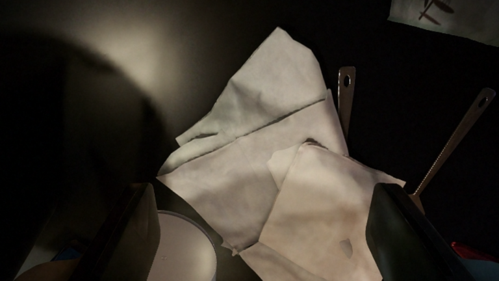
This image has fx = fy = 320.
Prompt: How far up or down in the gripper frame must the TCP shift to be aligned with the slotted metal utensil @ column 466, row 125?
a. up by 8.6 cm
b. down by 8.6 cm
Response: b. down by 8.6 cm

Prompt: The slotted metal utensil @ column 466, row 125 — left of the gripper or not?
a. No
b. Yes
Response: a. No

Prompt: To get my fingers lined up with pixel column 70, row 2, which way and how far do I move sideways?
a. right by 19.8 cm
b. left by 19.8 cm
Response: b. left by 19.8 cm

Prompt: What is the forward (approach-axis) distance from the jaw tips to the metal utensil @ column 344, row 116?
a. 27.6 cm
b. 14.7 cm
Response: a. 27.6 cm

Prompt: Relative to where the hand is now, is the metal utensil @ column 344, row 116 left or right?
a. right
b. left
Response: a. right

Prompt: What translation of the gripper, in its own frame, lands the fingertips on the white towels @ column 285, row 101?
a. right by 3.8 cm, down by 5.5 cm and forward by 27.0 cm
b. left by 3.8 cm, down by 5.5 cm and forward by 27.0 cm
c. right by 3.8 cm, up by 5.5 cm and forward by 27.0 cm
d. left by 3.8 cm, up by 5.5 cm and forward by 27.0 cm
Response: a. right by 3.8 cm, down by 5.5 cm and forward by 27.0 cm

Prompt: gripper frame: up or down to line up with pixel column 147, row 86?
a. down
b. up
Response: a. down

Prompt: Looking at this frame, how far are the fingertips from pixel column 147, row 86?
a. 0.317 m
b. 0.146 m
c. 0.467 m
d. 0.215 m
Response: a. 0.317 m

